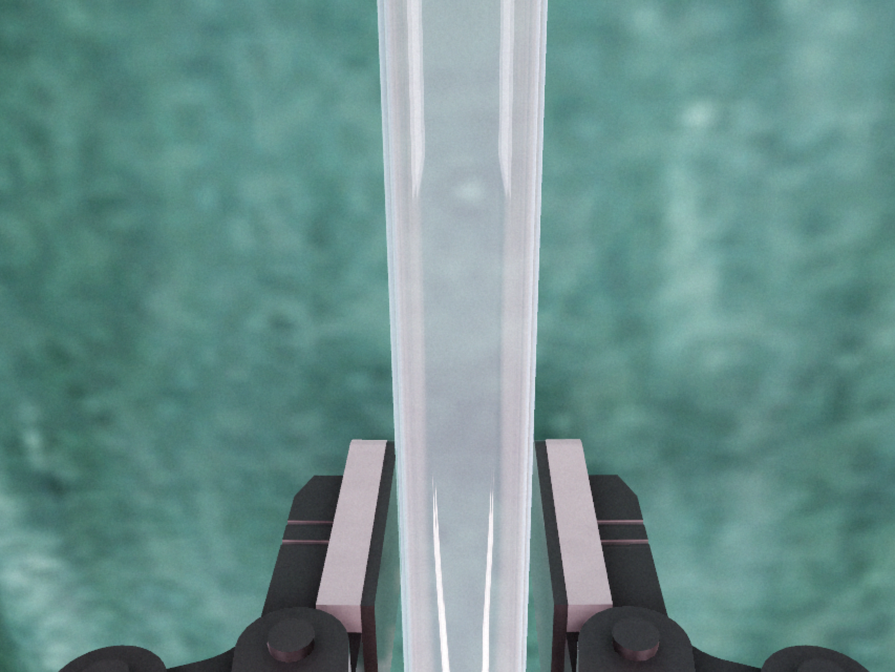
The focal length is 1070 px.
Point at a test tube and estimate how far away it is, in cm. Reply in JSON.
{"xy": [490, 124], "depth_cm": 11.6}
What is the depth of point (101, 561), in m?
0.194
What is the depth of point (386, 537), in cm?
13.4
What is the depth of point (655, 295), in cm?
16.8
